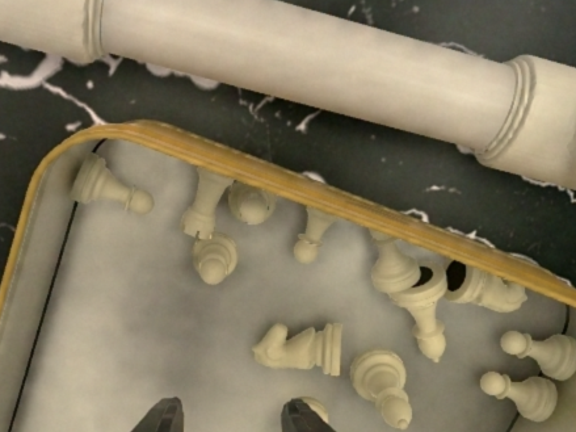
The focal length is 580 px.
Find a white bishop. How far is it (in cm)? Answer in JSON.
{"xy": [425, 307], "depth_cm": 19.3}
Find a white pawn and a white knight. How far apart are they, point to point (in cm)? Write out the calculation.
White pawn: at (206, 256), depth ≈ 18.4 cm
White knight: at (297, 352), depth ≈ 20.1 cm
Gap across the image ≈ 4.4 cm
Depth gap = 20.1 - 18.4 = 1.7 cm
Distance = √(gap across the image² + depth gap²) = √(4.4² + 1.7²) = 4.7 cm
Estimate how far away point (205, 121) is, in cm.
19.3
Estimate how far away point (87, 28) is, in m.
0.15
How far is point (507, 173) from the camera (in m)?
0.20
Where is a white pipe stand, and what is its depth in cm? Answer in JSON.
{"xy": [564, 117], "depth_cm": 16.3}
